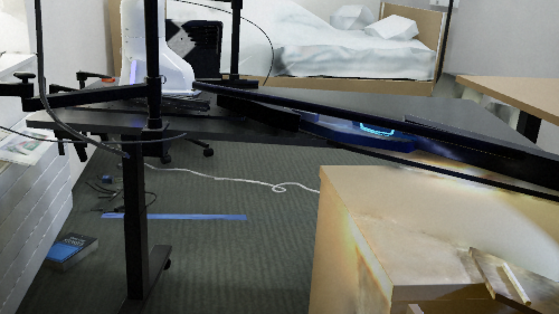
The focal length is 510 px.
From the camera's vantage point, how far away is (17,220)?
149.7 cm

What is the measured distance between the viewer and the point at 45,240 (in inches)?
69.38

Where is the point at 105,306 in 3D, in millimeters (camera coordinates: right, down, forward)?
(-590, 508, 1727)

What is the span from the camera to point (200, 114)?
49.57 inches

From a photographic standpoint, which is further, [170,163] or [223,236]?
[170,163]

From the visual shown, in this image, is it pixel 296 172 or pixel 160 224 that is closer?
pixel 160 224

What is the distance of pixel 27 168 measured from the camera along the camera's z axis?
1587mm

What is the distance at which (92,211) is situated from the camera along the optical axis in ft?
7.828

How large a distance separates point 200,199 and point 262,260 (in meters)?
0.651

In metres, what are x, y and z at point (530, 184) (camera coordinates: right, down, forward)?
(0.469, 0.052, 0.952)

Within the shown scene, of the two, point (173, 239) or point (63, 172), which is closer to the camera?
point (63, 172)

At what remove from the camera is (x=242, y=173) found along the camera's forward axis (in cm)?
295.4

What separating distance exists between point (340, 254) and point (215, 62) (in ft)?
8.082

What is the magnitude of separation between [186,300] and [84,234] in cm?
66.7

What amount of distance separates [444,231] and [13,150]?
121.4 cm

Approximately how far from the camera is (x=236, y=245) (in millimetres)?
2171

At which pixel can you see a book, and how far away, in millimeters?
(62, 260), 1908 millimeters

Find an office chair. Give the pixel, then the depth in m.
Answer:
(205,25), 2.996 m

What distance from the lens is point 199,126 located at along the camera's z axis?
1189 millimetres
